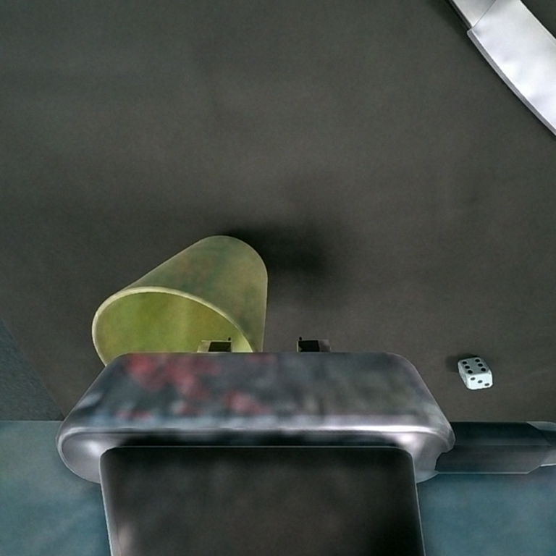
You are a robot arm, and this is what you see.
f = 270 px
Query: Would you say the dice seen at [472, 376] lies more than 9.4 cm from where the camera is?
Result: Yes
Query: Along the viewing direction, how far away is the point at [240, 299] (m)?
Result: About 0.118 m
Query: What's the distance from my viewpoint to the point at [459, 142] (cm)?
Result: About 13.8 cm
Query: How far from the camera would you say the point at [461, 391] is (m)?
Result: About 0.223 m
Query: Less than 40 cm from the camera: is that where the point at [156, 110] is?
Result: Yes
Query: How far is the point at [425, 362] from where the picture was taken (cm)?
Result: About 21.3 cm
